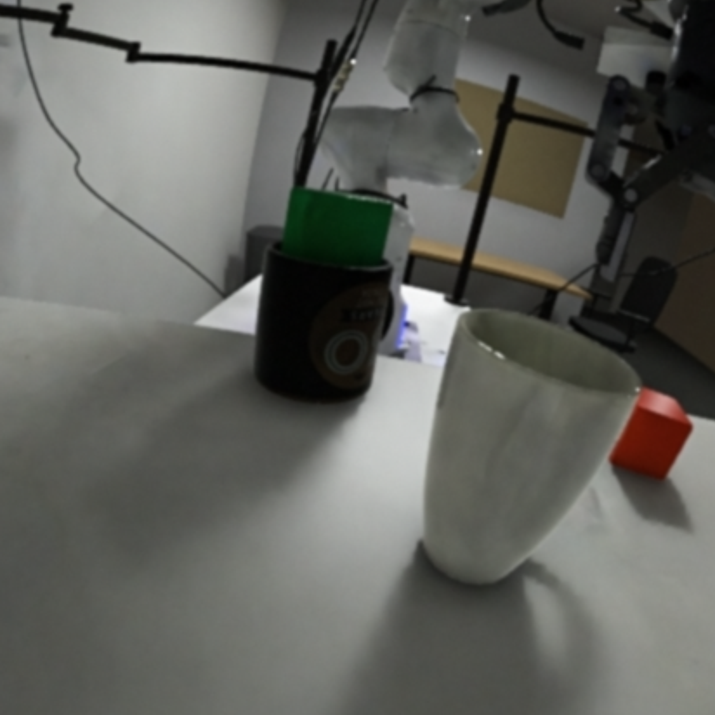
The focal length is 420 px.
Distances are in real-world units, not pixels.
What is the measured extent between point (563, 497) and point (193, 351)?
0.281m

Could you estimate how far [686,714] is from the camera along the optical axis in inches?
3.28

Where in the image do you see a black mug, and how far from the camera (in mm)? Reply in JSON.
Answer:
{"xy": [306, 346], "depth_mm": 255}

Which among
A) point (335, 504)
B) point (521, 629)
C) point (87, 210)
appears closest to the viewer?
point (521, 629)

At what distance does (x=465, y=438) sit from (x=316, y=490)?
0.099 meters

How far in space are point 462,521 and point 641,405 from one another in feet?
0.618

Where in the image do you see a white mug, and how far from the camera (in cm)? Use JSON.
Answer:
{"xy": [559, 403], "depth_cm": 10.5}

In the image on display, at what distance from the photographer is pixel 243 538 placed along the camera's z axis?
162mm

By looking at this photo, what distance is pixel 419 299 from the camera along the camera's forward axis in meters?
1.188

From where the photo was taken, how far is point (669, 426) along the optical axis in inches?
9.02

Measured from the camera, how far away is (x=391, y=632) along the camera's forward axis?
0.427 feet

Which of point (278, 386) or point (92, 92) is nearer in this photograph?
point (278, 386)

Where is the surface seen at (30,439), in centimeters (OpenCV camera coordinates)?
(-18.7, 4.1, 18.4)

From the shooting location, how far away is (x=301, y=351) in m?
0.257

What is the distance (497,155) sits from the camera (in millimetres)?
1043

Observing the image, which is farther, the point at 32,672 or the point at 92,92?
the point at 92,92

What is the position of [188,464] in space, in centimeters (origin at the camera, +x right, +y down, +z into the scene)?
(-8.8, 5.3, 19.8)

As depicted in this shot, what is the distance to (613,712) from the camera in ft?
0.305

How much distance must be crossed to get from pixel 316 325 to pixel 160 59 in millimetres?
1072
